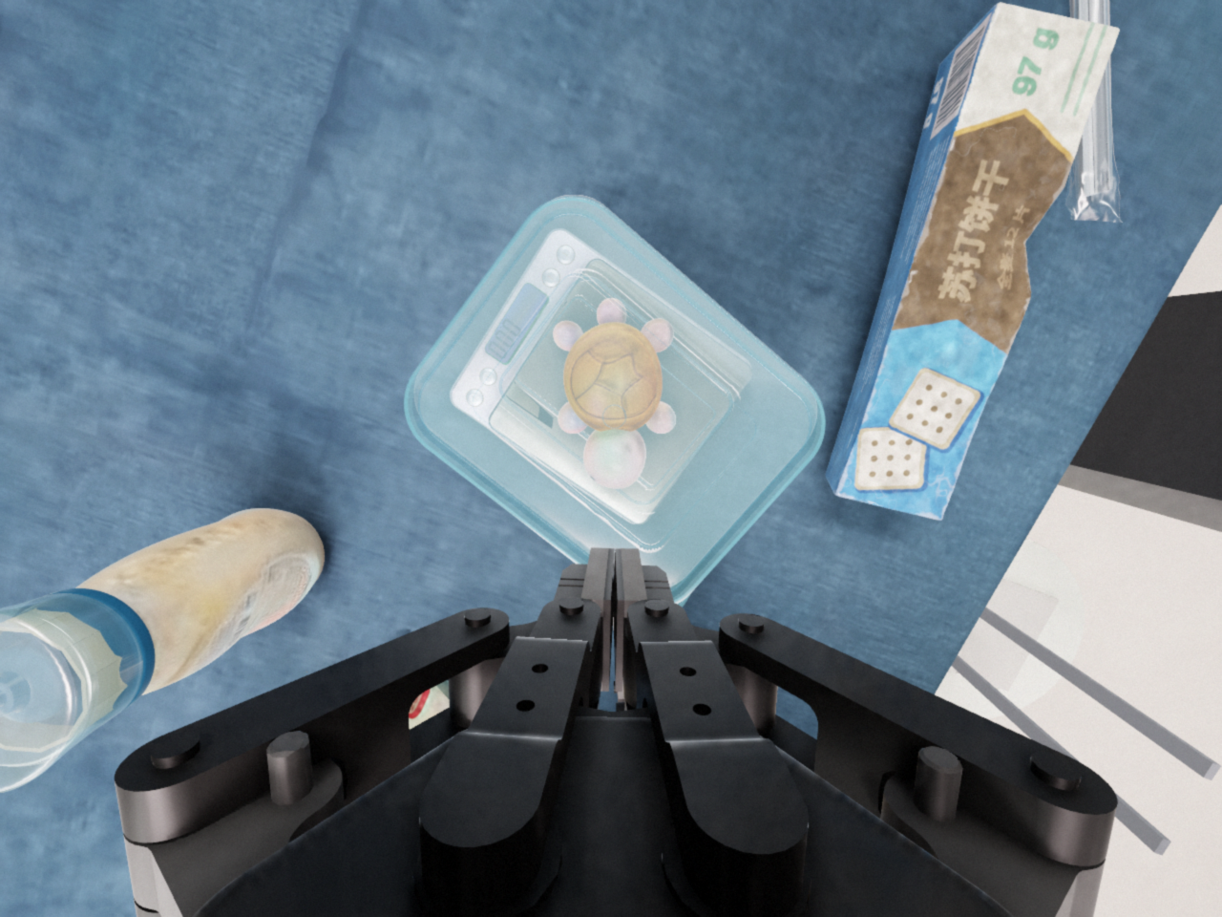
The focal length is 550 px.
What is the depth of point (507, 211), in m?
0.274
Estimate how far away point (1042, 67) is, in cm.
21.6
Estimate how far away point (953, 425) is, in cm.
24.6
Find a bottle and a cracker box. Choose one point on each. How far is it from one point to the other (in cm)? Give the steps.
Bottle: pixel (242, 586), depth ≈ 23.4 cm
Cracker box: pixel (911, 387), depth ≈ 24.2 cm
Gap in the image plane ≈ 30.3 cm
Depth gap = 24.2 - 23.4 = 0.8 cm
Distance = √(gap in the image plane² + depth gap²) = √(30.3² + 0.8²) = 30.3 cm
